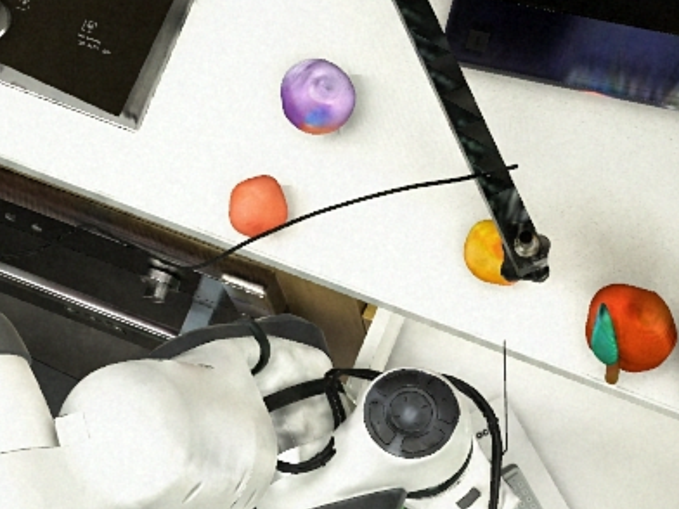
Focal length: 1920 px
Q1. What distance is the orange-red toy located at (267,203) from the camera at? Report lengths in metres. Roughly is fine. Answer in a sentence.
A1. I'd estimate 1.7 meters.

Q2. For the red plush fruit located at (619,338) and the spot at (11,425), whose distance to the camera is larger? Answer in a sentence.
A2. The more distant is the red plush fruit located at (619,338).

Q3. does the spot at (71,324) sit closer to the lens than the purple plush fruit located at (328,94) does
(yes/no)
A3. No

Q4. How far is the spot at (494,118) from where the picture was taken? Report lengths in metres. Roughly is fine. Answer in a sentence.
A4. Its depth is about 1.7 meters.

